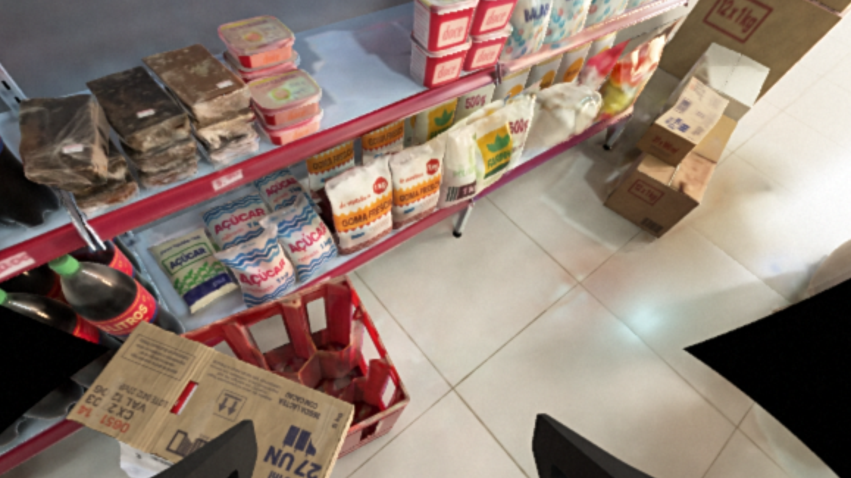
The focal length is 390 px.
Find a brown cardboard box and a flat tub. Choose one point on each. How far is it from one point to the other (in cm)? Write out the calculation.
Brown cardboard box: at (679, 188), depth ~ 132.1 cm
Flat tub: at (303, 97), depth ~ 64.8 cm
Offset in the image plane ~ 112.3 cm
Depth offset = 132.1 - 64.8 = 67.3 cm
Distance = sqrt(offset in the image plane**2 + depth offset**2) = sqrt(112.3**2 + 67.3**2) = 130.9 cm
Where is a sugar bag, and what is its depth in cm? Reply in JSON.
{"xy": [200, 283], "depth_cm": 90.9}
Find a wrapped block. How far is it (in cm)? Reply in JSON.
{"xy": [75, 152], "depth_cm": 48.6}
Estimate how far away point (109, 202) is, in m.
0.575
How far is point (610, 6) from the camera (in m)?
1.013
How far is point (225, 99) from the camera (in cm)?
57.3
